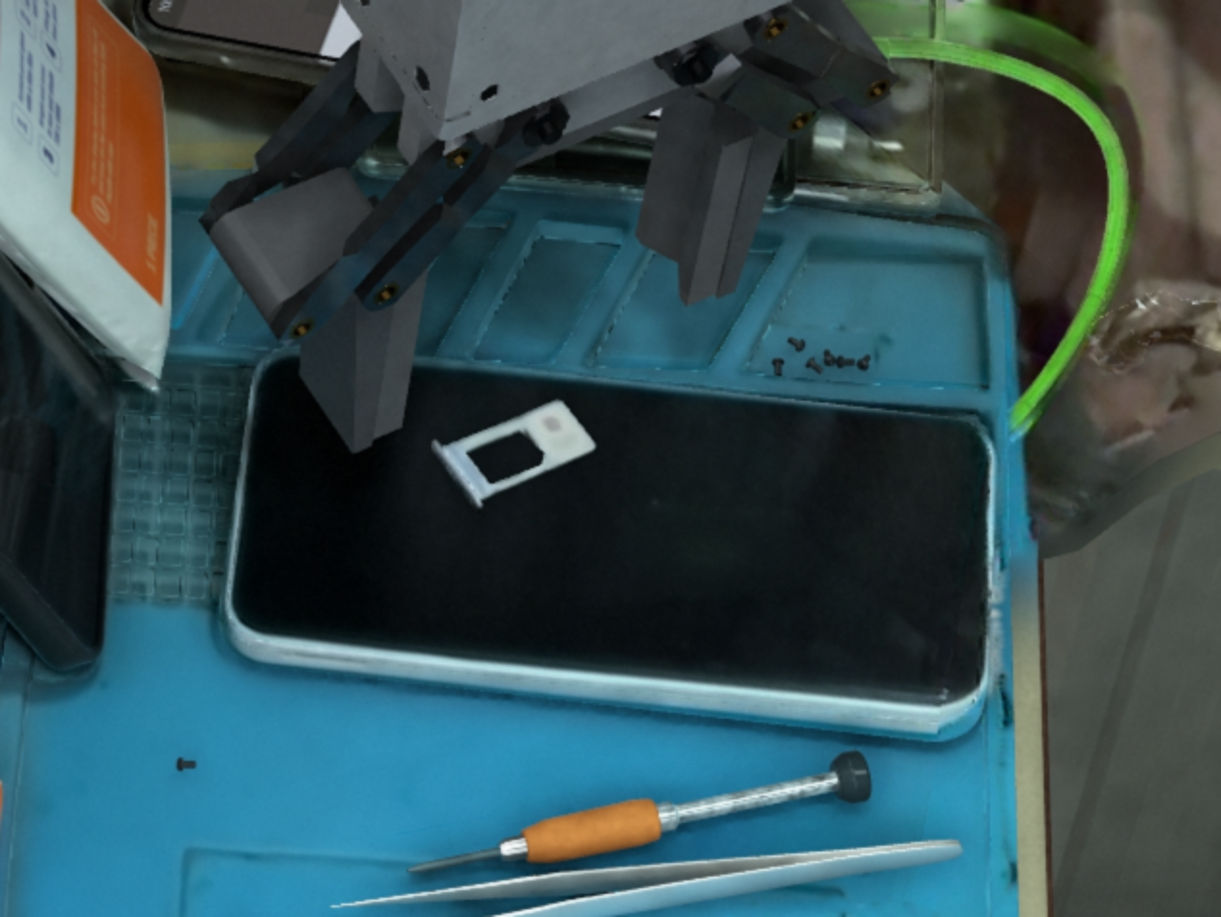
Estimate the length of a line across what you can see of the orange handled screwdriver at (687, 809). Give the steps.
Real size ≈ 9.7 cm
Edges: (414, 865), (870, 773)
Size in the image = √((870 − 414)² + (865 − 773)²) = 465 px
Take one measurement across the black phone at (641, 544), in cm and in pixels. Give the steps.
Real size ≈ 16.2 cm
Edges: (235, 498), (991, 584)
Size in the image = √((991 − 235)² + (584 − 498)²) = 761 px
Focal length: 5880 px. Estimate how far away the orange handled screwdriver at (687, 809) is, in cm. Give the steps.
Depth = focal length × real size / size in the image = 5880 × 9.7 / 465 = 122.7 cm
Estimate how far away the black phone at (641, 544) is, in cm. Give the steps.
Depth = focal length × real size / size in the image = 5880 × 16.2 / 761 = 125.2 cm
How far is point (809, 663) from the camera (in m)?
1.233
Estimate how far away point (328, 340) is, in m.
1.203
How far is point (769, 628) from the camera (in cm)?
123.7
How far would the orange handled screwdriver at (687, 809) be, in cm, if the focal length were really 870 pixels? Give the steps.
Depth = focal length × real size / size in the image = 870 × 9.7 / 465 = 18.1 cm
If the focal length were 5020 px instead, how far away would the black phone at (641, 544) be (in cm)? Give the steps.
Depth = focal length × real size / size in the image = 5020 × 16.2 / 761 = 106.9 cm
